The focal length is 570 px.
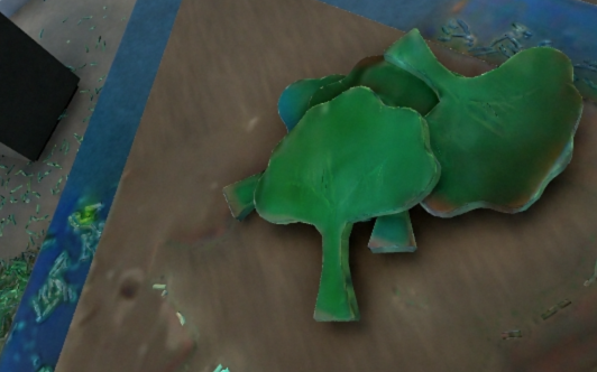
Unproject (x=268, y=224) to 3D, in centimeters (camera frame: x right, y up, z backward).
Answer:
(-0.9, -1.1, -16.7)

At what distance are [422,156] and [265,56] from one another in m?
0.084

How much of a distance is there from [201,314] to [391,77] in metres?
0.086

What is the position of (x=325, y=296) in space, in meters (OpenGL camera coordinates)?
(0.007, -0.027, -0.140)

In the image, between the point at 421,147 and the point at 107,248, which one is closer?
the point at 421,147

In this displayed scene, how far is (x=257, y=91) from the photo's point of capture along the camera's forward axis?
0.191m

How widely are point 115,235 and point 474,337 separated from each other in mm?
117

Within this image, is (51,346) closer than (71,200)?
Yes

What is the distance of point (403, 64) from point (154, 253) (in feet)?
0.309

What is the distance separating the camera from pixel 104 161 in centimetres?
21.6

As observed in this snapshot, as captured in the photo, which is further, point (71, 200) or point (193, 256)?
point (71, 200)

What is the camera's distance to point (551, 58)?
143mm

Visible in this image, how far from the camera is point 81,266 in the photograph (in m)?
0.198

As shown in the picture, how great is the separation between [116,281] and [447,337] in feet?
0.338

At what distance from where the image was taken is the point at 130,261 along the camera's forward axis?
0.592 ft

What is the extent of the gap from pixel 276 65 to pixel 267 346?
0.094 m

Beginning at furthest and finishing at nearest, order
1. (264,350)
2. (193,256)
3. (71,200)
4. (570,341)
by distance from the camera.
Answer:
(71,200), (193,256), (264,350), (570,341)

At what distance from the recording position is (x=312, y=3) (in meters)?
0.200

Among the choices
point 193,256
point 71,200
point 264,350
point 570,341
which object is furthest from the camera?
point 71,200

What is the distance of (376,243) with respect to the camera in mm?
141

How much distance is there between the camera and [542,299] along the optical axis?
12.9 centimetres

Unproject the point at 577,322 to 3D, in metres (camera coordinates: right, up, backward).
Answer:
(0.062, -0.030, -0.124)

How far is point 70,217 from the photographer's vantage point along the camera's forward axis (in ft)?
0.685
